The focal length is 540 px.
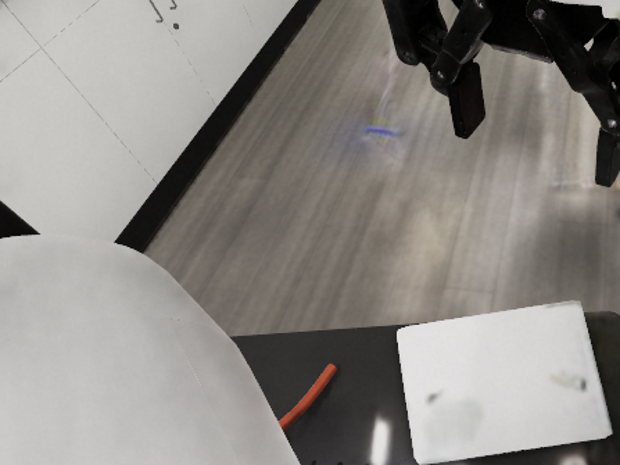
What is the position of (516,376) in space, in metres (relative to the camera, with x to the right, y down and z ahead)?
(0.213, 0.147, 0.521)

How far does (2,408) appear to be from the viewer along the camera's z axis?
0.119 meters

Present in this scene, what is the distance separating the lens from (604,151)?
21.2 cm

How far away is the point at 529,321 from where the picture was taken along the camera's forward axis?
55.0 cm

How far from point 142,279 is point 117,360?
37 millimetres

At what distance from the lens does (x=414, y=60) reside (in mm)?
257

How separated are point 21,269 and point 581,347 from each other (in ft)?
1.669

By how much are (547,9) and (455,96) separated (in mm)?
86

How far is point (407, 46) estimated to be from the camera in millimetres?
254

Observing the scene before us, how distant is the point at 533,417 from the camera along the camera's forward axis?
0.494 m

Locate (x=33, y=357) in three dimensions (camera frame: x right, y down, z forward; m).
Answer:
(-0.050, 0.024, 0.129)

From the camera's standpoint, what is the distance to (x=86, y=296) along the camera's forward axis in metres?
0.148

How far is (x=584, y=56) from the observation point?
0.584 ft

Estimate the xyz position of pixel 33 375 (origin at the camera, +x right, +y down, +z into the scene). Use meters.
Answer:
(-0.049, 0.026, 0.125)

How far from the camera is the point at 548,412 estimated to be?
0.490 m
